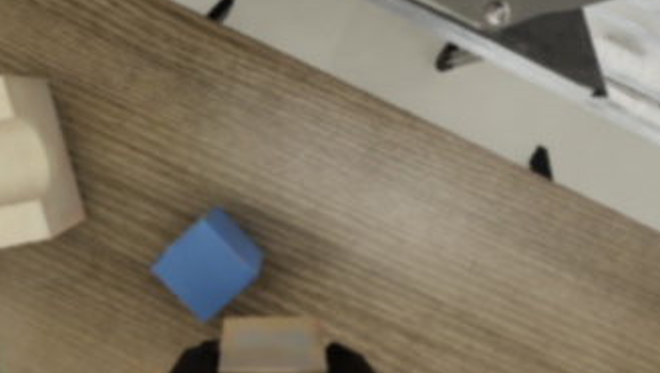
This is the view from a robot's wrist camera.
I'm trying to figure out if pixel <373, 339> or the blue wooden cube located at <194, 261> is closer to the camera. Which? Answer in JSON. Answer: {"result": "blue wooden cube located at <194, 261>"}
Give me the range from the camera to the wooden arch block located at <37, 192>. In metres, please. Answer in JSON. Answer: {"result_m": 0.162}
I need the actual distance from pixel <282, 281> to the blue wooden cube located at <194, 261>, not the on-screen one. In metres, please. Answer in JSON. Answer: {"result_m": 0.047}
